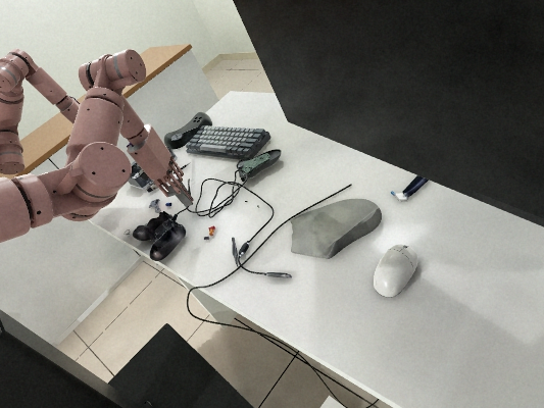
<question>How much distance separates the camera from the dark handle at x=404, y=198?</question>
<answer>around 831 millimetres</answer>
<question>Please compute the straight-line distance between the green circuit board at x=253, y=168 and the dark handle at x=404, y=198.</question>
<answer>around 435 millimetres</answer>
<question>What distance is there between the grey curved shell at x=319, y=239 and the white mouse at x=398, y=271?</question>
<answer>around 202 millimetres</answer>
